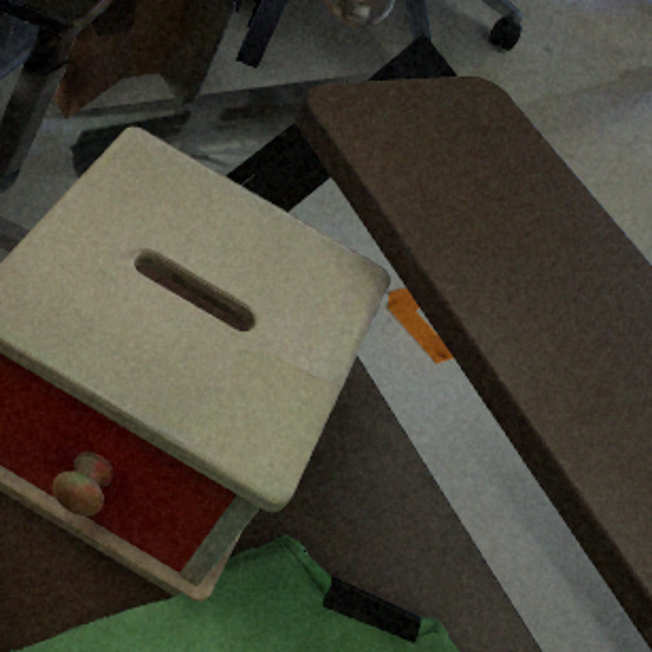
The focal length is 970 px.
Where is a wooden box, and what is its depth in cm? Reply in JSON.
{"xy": [162, 351], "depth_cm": 39.5}
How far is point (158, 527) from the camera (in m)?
0.43
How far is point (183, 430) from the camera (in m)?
0.38
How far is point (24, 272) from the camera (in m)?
0.40
